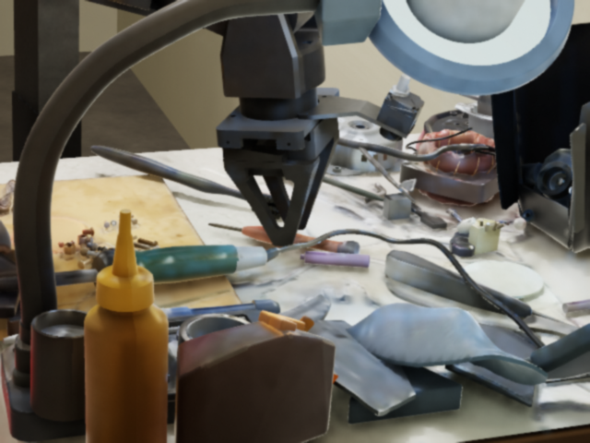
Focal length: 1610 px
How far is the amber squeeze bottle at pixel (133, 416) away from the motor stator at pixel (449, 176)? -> The motor stator at pixel (449, 176) lies at a distance from the amber squeeze bottle at pixel (133, 416) of about 18.9 inches.
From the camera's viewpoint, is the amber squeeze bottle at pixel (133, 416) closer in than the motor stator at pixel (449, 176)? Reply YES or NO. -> YES
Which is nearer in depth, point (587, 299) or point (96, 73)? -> Of point (587, 299) and point (96, 73), nearest the camera position is point (96, 73).
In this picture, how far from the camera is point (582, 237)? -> Judging by eye, point (582, 237) is 47.4 inches from the camera.
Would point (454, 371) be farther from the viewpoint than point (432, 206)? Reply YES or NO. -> NO
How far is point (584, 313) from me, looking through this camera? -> The camera is separated from point (584, 313) by 44.8 inches.
